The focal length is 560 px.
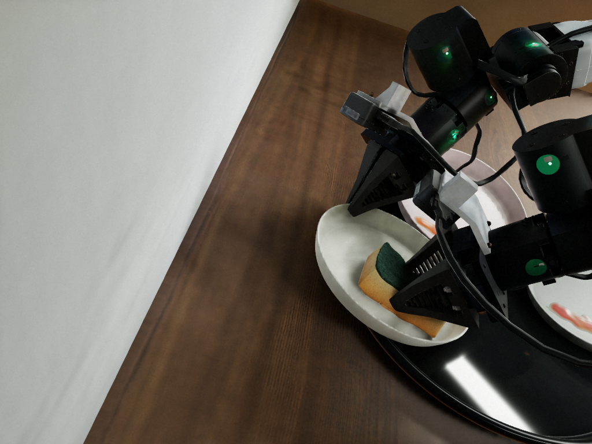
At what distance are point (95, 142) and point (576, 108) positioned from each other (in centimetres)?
122.5

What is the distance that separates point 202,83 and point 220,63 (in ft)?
0.201

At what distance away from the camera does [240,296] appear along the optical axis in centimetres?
54.4

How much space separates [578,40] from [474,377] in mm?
362

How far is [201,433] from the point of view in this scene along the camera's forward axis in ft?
1.405

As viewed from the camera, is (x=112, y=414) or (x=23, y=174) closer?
(x=23, y=174)

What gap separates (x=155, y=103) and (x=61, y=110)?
11.9cm

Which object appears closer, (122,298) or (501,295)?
(122,298)

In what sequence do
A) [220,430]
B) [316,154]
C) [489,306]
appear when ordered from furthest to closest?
[316,154] → [220,430] → [489,306]

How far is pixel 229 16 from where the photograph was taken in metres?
0.442

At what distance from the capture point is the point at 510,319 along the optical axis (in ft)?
2.044

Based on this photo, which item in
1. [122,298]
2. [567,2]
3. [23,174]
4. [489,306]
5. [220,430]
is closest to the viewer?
[23,174]

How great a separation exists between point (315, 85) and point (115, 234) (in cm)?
69.6

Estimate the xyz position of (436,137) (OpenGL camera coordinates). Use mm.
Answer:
(151, 91, -605)

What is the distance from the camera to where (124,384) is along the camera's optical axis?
0.441 metres

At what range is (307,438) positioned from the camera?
0.450 meters

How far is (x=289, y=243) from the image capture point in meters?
0.623

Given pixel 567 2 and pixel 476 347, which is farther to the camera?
pixel 567 2

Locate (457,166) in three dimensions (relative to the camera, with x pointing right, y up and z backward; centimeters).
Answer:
(22.2, 7.6, -77.6)

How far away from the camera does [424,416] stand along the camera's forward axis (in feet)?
1.630

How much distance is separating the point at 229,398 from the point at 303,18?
91.5cm

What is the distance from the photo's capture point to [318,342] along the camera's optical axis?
1.730ft

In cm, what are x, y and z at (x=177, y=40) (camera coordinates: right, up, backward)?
(-6.4, 9.8, -30.5)
